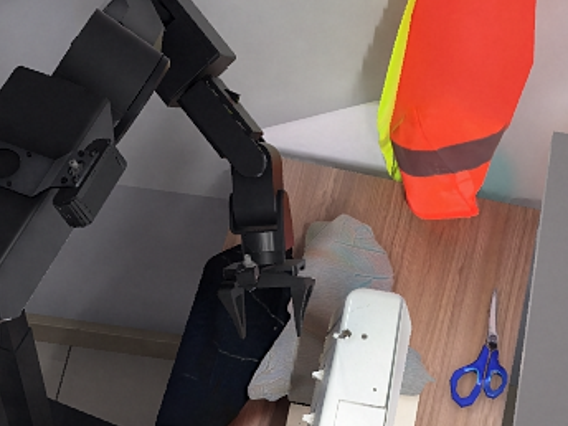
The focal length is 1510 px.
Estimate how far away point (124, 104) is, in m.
1.677
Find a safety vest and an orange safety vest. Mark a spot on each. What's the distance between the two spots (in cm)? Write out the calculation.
Safety vest: at (388, 104), depth ≈ 212.6 cm
Orange safety vest: at (453, 146), depth ≈ 215.8 cm
Gap in the image plane ≈ 10.9 cm
Depth gap = 215.8 - 212.6 = 3.2 cm
Distance = √(gap in the image plane² + depth gap²) = √(10.9² + 3.2²) = 11.4 cm
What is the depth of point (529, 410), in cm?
118.2
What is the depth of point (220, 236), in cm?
272.7
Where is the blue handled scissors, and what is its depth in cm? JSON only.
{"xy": [492, 322], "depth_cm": 224.7}
